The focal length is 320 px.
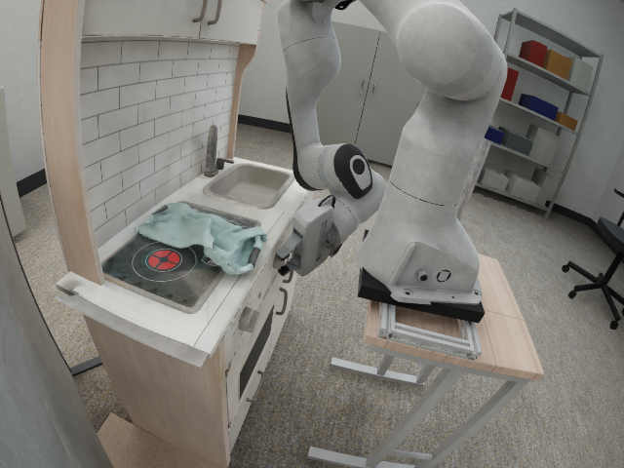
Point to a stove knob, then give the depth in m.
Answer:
(252, 315), 0.465 m

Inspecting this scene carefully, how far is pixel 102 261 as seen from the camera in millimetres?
430

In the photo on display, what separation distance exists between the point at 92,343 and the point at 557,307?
2.173 meters

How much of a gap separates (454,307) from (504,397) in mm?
219

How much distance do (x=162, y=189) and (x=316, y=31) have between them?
1.429 feet

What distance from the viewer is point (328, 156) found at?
619 millimetres

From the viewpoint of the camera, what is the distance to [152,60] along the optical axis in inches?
17.83

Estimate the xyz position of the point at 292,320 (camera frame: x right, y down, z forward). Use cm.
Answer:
(-7.1, 30.4, 111.8)

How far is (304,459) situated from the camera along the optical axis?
0.688 metres

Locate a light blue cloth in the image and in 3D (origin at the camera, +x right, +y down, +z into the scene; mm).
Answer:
(241,248), at (-112, 22, 507)

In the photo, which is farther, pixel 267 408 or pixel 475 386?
pixel 475 386

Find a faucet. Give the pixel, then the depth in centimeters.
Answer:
(211, 166), 65.5 centimeters

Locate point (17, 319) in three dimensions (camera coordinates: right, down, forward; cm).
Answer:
(-44.0, 12.7, 33.1)

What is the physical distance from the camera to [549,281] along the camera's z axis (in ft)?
5.493

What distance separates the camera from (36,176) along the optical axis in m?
1.495

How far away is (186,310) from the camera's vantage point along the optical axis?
39.3cm

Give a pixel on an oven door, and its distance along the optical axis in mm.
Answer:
[239, 370], 522 mm

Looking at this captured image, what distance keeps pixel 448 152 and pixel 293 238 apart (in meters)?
0.307

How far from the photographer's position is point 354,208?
64.2 centimetres

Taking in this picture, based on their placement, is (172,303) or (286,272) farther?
(286,272)

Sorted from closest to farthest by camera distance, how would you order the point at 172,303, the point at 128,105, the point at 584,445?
the point at 172,303
the point at 128,105
the point at 584,445
